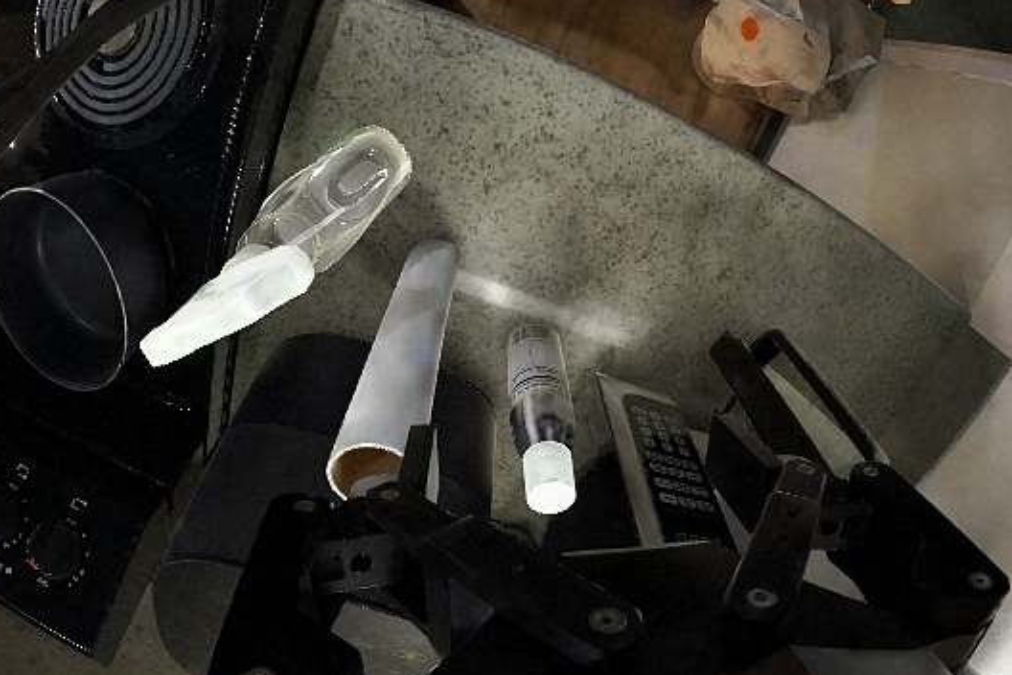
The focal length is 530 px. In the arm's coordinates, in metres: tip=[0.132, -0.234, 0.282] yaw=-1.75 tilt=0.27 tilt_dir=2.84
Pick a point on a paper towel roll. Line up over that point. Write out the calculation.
Paper towel roll: at (395, 374)
Going straight down, the gripper lands at: (523, 186)
Gap right in the image ~ -0.078 m
Gap up in the image ~ -0.048 m
Image right, in the arm's axes = (cos(yaw), sin(yaw)) = (cos(-1.75), sin(-1.75)) = (-0.178, -0.984)
Image up, in the arm's axes = (-sin(yaw), cos(yaw)) = (0.984, -0.178)
Move = gap right * image right + gap up * image up = -0.078 * (-0.178, -0.984) + (-0.048) * (0.984, -0.178) = (-0.033, 0.085) m
Target = tip + move = (0.132, -0.234) + (-0.033, 0.085) = (0.099, -0.149) m
Distance to move = sqrt((-0.033)**2 + 0.085**2) = 0.091 m
Already lined up (within 0.02 m)? 0.091 >= 0.02, so no
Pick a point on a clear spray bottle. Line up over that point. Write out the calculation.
Clear spray bottle: at (355, 177)
Going straight down, the gripper lands at: (523, 186)
Gap right in the image ~ -0.114 m
Gap up in the image ~ 0.039 m
Image right, in the arm's axes = (cos(yaw), sin(yaw)) = (cos(-1.75), sin(-1.75)) = (-0.178, -0.984)
Image up, in the arm's axes = (-sin(yaw), cos(yaw)) = (0.984, -0.178)
Move = gap right * image right + gap up * image up = -0.114 * (-0.178, -0.984) + 0.039 * (0.984, -0.178) = (0.059, 0.105) m
Target = tip + move = (0.132, -0.234) + (0.059, 0.105) = (0.191, -0.129) m
Distance to move = sqrt(0.059**2 + 0.105**2) = 0.120 m
Already lined up (within 0.02 m)? 0.120 >= 0.02, so no
